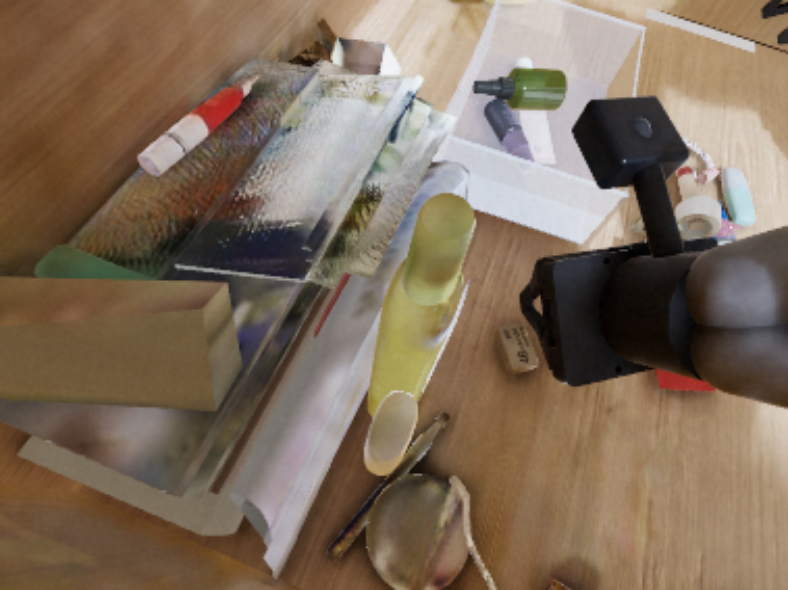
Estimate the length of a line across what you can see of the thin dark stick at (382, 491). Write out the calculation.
True span: about 12.3 cm
Edges: (329, 558), (447, 413)
Apparent span = sqrt((447 - 329)^2 + (558 - 413)^2) = 187 px
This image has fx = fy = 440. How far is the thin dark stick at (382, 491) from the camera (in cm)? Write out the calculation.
Distance = focal length * true span / apparent span = 440 * 12.3 / 187 = 28.9 cm
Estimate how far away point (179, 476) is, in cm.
18.0
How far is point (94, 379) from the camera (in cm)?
16.0
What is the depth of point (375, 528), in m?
0.290
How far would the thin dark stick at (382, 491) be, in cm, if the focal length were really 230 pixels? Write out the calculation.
Distance = focal length * true span / apparent span = 230 * 12.3 / 187 = 15.1 cm
